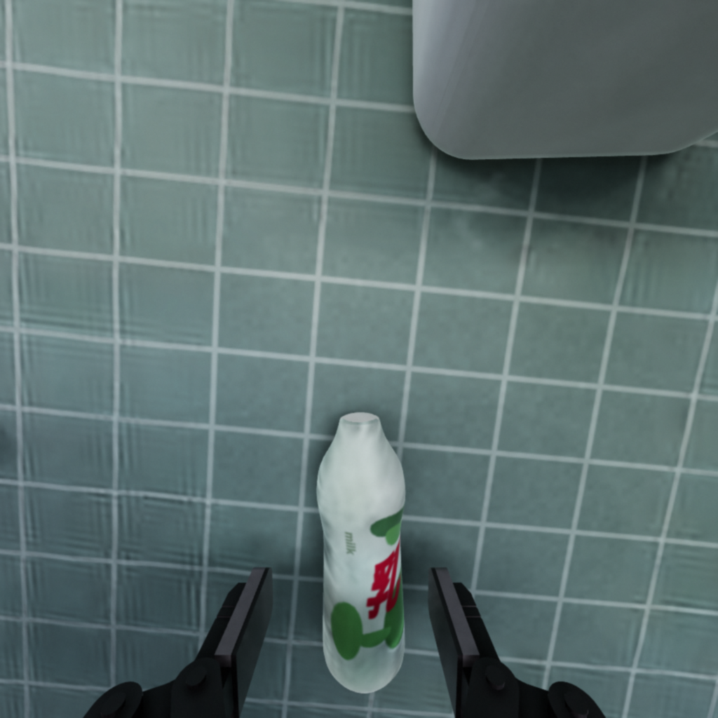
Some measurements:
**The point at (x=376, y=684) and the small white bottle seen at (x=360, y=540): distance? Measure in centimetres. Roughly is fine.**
6 cm

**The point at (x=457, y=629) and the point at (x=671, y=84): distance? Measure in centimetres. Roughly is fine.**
18 cm

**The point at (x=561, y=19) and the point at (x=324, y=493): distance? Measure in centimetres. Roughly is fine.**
16 cm

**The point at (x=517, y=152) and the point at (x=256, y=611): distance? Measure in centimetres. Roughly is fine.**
20 cm

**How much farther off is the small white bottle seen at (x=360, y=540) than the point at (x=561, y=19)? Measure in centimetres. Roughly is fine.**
by 5 cm

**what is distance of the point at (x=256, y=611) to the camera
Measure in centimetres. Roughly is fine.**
It's roughly 11 cm from the lens.

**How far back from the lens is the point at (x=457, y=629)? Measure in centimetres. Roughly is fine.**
10 cm.

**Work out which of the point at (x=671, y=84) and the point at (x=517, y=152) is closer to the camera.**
The point at (x=671, y=84), by the look of it.

